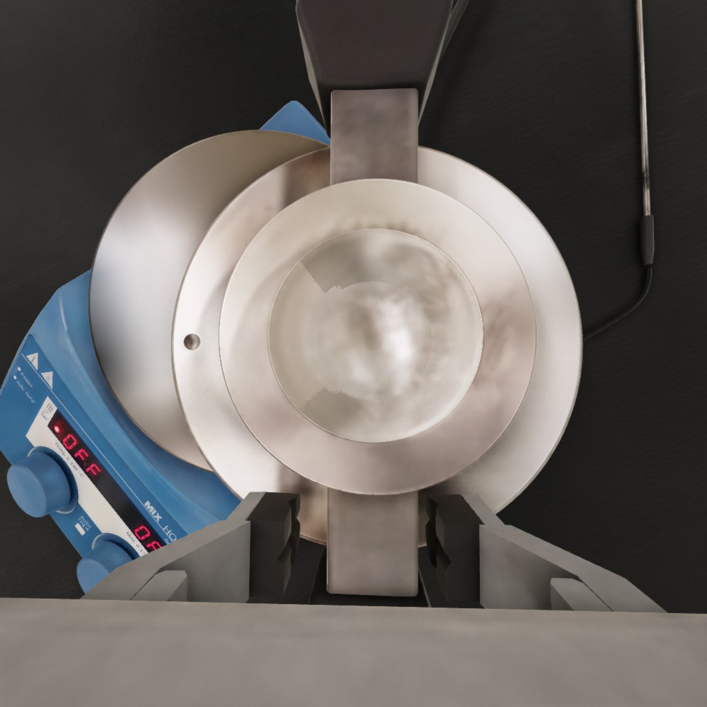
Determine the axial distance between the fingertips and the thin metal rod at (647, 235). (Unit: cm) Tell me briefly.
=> 9.0 centimetres.
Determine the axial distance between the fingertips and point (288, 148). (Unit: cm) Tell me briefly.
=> 1.7 centimetres.
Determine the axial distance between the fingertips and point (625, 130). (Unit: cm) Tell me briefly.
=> 9.4 centimetres.
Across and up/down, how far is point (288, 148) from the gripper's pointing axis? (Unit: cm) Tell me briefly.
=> Shift 2.9 centimetres to the left and 13.2 centimetres up.
